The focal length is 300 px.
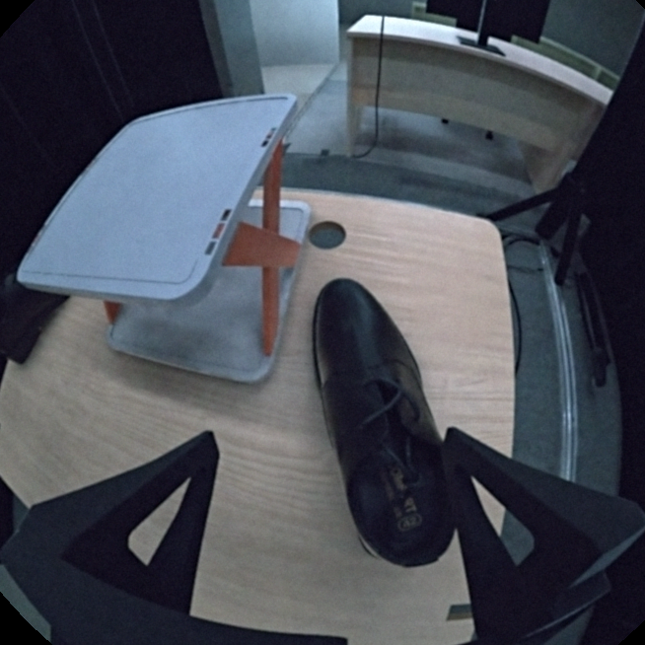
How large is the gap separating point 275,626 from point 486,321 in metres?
0.422

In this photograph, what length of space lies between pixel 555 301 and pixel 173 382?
1.391 meters

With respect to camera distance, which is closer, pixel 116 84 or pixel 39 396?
pixel 39 396

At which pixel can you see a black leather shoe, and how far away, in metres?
(410,530), 0.203 metres

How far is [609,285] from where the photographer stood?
2.977 ft

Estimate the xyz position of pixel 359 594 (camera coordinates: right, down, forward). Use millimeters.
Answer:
(33, 270, 209)

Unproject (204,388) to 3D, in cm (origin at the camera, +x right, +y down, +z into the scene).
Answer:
(-13.1, 7.3, 31.0)

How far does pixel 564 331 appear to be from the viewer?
0.972 meters

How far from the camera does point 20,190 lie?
0.685 metres

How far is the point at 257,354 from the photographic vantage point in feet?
1.019

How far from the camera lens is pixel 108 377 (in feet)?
1.049

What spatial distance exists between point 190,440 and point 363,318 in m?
0.205

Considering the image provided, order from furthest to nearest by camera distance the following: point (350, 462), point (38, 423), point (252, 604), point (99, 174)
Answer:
point (38, 423) → point (99, 174) → point (252, 604) → point (350, 462)

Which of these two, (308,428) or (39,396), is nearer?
(308,428)

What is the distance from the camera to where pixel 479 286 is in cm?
34.0

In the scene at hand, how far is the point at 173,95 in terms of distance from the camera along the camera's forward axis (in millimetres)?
1046

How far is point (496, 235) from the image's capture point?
0.374 m

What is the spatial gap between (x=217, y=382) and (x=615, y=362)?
1546 millimetres
